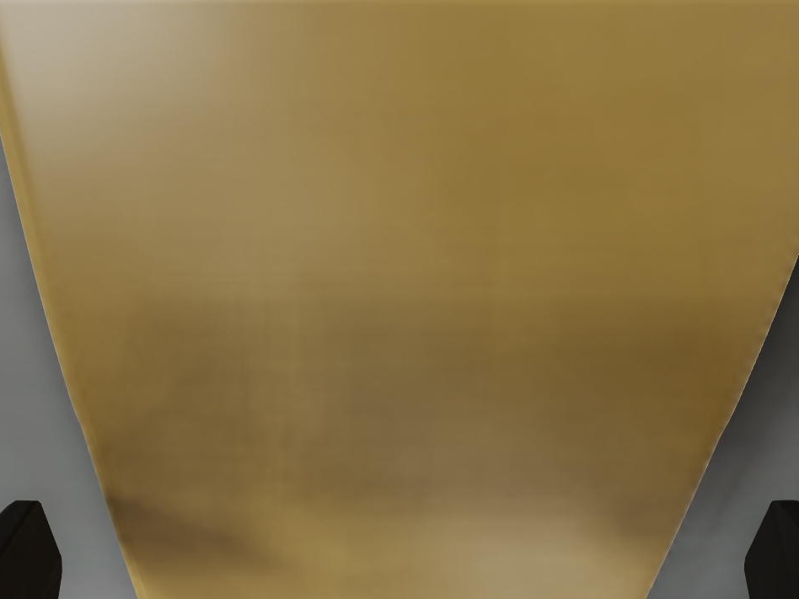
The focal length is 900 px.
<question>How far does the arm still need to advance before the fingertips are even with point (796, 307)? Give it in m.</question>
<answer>Roughly 0.023 meters ahead of the tips.</answer>
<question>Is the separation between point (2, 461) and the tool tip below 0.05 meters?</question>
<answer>No.</answer>
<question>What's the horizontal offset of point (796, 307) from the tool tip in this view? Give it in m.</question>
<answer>About 0.052 meters right.</answer>
